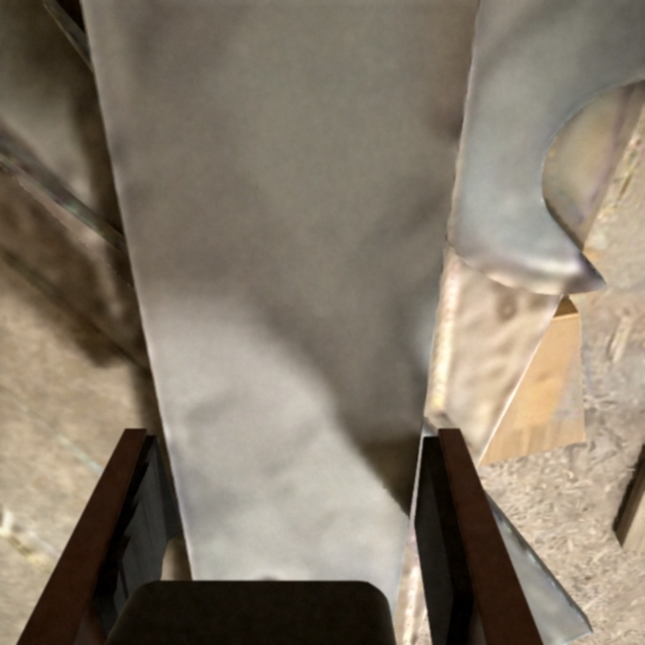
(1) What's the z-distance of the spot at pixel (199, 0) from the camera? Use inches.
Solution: 3.4
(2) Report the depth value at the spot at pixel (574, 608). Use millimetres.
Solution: 193
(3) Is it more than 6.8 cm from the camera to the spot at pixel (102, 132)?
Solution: Yes
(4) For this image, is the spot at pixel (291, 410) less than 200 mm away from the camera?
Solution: Yes
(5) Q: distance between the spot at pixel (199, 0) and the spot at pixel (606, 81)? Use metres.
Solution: 0.071
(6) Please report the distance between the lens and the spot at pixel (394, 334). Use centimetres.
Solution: 11.4
